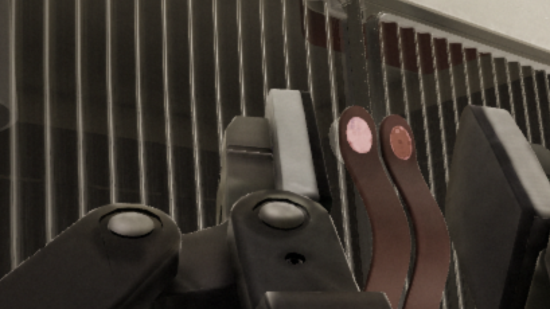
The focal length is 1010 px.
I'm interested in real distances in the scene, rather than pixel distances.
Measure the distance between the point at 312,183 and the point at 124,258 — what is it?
34 millimetres

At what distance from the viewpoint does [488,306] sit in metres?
0.146

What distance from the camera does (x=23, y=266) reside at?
10.5 cm

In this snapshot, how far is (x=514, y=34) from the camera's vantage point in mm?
479

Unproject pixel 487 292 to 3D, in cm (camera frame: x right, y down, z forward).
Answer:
(3.0, 2.0, 14.7)

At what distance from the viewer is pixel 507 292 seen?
0.458 ft

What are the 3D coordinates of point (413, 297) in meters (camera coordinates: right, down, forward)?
(0.050, 0.051, 0.370)

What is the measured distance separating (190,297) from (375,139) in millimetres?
270

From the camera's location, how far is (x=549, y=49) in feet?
1.641

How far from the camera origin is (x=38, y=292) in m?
0.102

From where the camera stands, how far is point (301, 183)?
0.134 metres

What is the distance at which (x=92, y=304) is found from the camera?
0.102 m

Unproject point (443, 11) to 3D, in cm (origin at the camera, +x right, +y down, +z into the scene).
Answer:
(7.3, -6.2, 44.0)

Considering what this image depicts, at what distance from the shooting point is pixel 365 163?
370 millimetres
